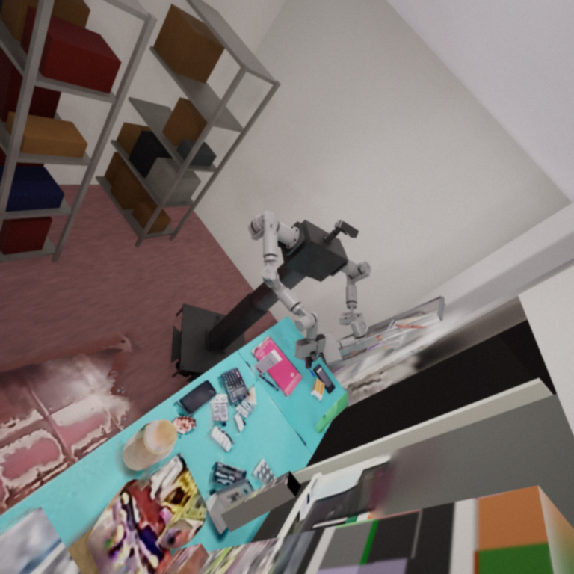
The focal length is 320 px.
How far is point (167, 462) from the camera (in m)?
1.11
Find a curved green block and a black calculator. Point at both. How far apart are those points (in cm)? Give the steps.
Curved green block: pixel (335, 409), depth ≈ 157.2 cm
Black calculator: pixel (235, 383), depth ≈ 146.0 cm
Gap in the image plane ≈ 49.5 cm
Depth gap = 157.2 − 146.0 = 11.2 cm
Distance = √(gap in the image plane² + depth gap²) = √(49.5² + 11.2²) = 50.8 cm
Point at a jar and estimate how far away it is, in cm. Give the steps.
Location: (132, 452)
Opposite edges: (135, 433), (154, 463)
Apparent size = √((154 − 135)² + (463 − 433)²) = 36 px
Physical size ≈ 10.8 cm
Depth = focal length × physical size / apparent size = 320 × 10.8 / 36 = 96.0 cm
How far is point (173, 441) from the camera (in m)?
0.99
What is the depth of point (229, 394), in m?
1.41
